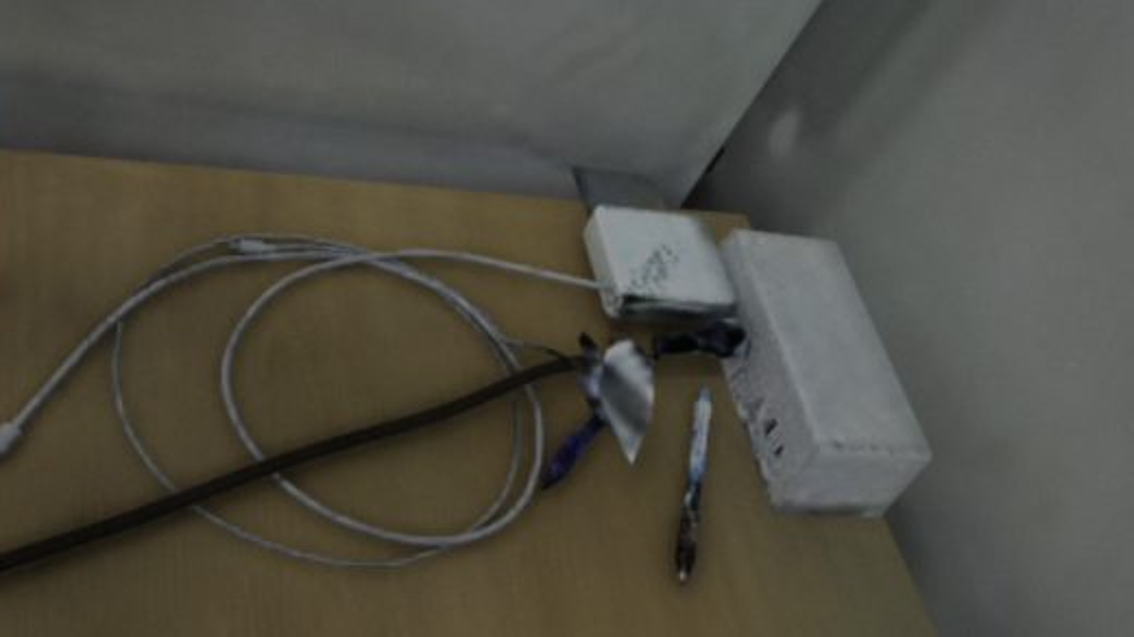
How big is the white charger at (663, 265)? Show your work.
Real size ≈ 8.6 cm
Opposite edges: (591, 260), (724, 270)
Apparent size = sqrt((724 - 591)^2 + (270 - 260)^2) = 133 px
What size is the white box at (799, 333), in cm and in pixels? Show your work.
Real size ≈ 18.9 cm
Opposite edges: (764, 231), (863, 516)
Apparent size = sqrt((863 - 764)^2 + (516 - 231)^2) = 302 px
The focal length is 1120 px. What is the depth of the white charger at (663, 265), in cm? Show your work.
Depth = focal length * real size / apparent size = 1120 * 8.6 / 133 = 72.4 cm
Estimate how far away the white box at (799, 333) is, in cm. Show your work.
Depth = focal length * real size / apparent size = 1120 * 18.9 / 302 = 70.1 cm
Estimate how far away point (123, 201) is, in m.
0.646
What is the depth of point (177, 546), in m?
0.531
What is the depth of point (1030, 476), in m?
0.698
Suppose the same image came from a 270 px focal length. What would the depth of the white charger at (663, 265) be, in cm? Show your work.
Depth = focal length * real size / apparent size = 270 * 8.6 / 133 = 17.5 cm
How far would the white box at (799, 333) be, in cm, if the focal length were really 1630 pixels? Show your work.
Depth = focal length * real size / apparent size = 1630 * 18.9 / 302 = 102.0 cm
